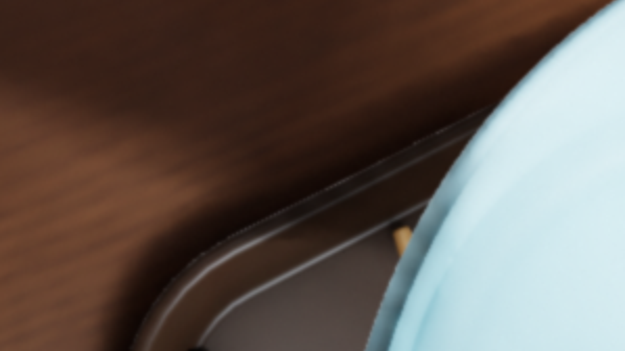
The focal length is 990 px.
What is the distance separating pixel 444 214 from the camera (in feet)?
0.277

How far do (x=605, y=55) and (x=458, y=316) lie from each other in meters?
0.045

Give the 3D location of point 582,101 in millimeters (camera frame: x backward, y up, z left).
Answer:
(-110, 8, -30)

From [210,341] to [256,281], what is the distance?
0.020 m

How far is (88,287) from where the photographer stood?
0.868 feet

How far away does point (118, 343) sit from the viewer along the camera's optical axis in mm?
263

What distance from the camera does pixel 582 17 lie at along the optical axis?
291 millimetres

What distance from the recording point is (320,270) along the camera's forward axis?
26.7cm

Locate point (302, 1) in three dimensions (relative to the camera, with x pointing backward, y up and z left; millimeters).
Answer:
(-282, 50, 3)

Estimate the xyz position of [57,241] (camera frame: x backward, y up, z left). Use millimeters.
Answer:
(-266, -18, 68)

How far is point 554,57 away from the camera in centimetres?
8.6

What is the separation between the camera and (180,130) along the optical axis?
0.897 ft

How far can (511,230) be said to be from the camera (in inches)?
5.12

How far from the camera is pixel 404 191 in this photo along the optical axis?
26.5 cm

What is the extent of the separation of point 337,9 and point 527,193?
163mm
